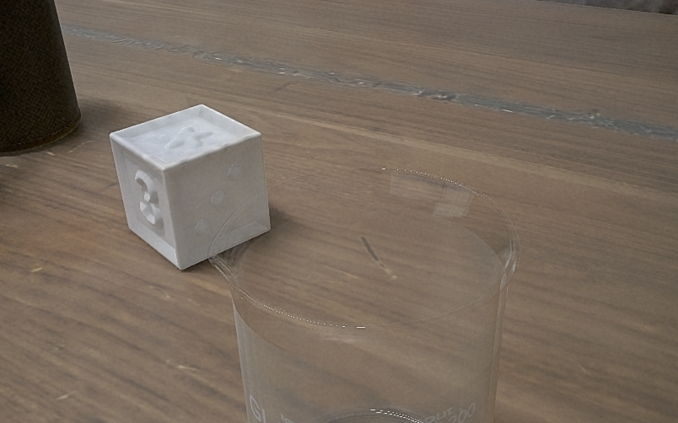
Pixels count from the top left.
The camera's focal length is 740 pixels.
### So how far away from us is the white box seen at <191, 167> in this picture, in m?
0.321 m

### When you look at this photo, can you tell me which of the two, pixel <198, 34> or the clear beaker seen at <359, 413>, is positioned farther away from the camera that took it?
pixel <198, 34>

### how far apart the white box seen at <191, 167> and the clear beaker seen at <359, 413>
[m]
0.183 m

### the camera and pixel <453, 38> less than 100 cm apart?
yes

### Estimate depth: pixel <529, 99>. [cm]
50.6 cm

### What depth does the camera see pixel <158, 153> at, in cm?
33.0 cm

